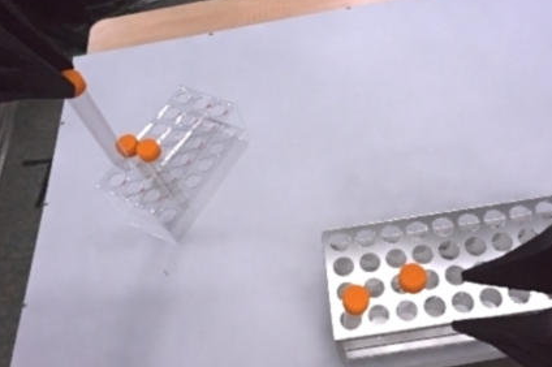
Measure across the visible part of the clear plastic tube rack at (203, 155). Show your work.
Physical span ≈ 16.7 cm
Opposite edges: (130, 224), (218, 99)
Apparent span = √((218 - 130)² + (224 - 99)²) = 153 px
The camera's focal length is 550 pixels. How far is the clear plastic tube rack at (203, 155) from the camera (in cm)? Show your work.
Depth = focal length × physical span / apparent span = 550 × 16.7 / 153 = 60.0 cm
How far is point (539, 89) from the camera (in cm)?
66.3
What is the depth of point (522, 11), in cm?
74.0
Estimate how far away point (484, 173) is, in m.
0.61
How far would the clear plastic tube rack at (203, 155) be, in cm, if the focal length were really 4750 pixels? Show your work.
Depth = focal length × physical span / apparent span = 4750 × 16.7 / 153 = 518.5 cm
